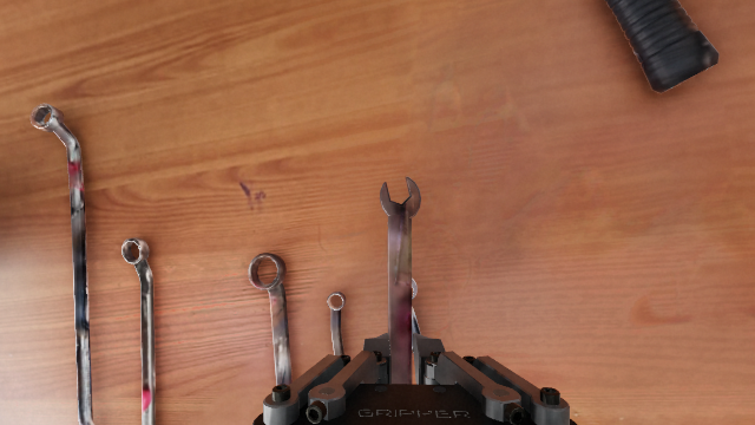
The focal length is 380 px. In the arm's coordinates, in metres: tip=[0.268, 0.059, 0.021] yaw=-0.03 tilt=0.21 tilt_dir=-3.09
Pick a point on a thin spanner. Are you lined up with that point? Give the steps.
Thin spanner: at (336, 321)
Spot straight below the gripper: (411, 313)
Error right in the picture ~ -0.056 m
Error up in the picture ~ -0.011 m
Picture right, in the arm's axes = (cos(yaw), sin(yaw)) = (cos(-0.03), sin(-0.03)) = (1.000, -0.030)
Picture up, in the arm's axes = (-sin(yaw), cos(yaw)) = (0.030, 1.000)
Move = error right * picture right + error up * picture up = -0.056 * (1.000, -0.030) + (-0.011) * (0.030, 1.000) = (-0.056, -0.009) m
New position = tip + move = (0.268, 0.059) + (-0.056, -0.009) = (0.212, 0.050) m
Distance to move = sqrt((-0.056)**2 + (-0.009)**2) = 0.057 m
Lined up (within 0.02 m)? 0.057 >= 0.02, so no
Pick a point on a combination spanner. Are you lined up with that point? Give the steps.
Combination spanner: at (278, 299)
Spot straight below the gripper: (411, 313)
Error right in the picture ~ -0.103 m
Error up in the picture ~ 0.004 m
Picture right, in the arm's axes = (cos(yaw), sin(yaw)) = (cos(-0.03), sin(-0.03)) = (1.000, -0.030)
Picture up, in the arm's axes = (-sin(yaw), cos(yaw)) = (0.030, 1.000)
Move = error right * picture right + error up * picture up = -0.103 * (1.000, -0.030) + 0.004 * (0.030, 1.000) = (-0.103, 0.007) m
New position = tip + move = (0.268, 0.059) + (-0.103, 0.007) = (0.165, 0.066) m
Distance to move = sqrt((-0.103)**2 + 0.007**2) = 0.103 m
Lined up (within 0.02 m)? 0.103 >= 0.02, so no
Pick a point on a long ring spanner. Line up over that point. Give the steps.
Long ring spanner: at (77, 198)
Spot straight below the gripper: (411, 313)
Error right in the picture ~ -0.295 m
Error up in the picture ~ 0.082 m
Picture right, in the arm's axes = (cos(yaw), sin(yaw)) = (cos(-0.03), sin(-0.03)) = (1.000, -0.030)
Picture up, in the arm's axes = (-sin(yaw), cos(yaw)) = (0.030, 1.000)
Move = error right * picture right + error up * picture up = -0.295 * (1.000, -0.030) + 0.082 * (0.030, 1.000) = (-0.293, 0.091) m
New position = tip + move = (0.268, 0.059) + (-0.293, 0.091) = (-0.025, 0.150) m
Distance to move = sqrt((-0.293)**2 + 0.091**2) = 0.307 m
Lined up before the move (within 0.02 m)? 0.307 >= 0.02, so no
